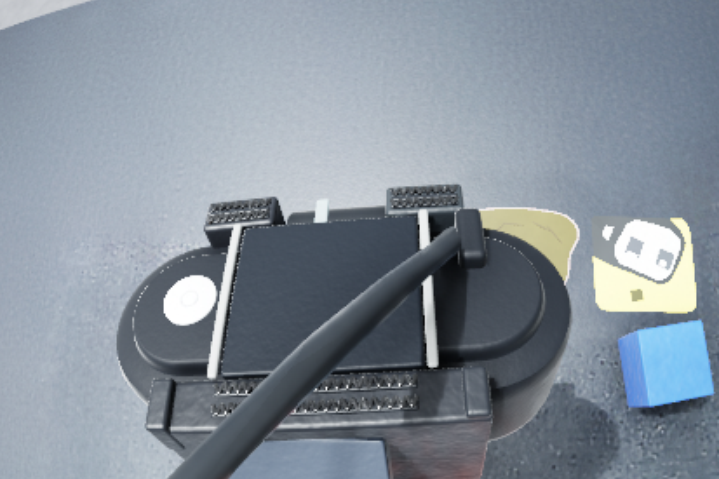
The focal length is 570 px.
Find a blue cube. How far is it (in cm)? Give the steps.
Pixel: (672, 378)
Edges: (659, 327), (671, 402)
Size in pixels = sqrt((671 - 659)^2 + (402 - 327)^2) = 76 px
True size: about 2.9 cm
Distance from the camera = focal length * true size / size in pixels = 570 * 2.9 / 76 = 21.8 cm
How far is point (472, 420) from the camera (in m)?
0.065
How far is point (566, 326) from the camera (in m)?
0.077
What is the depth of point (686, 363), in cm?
20.6
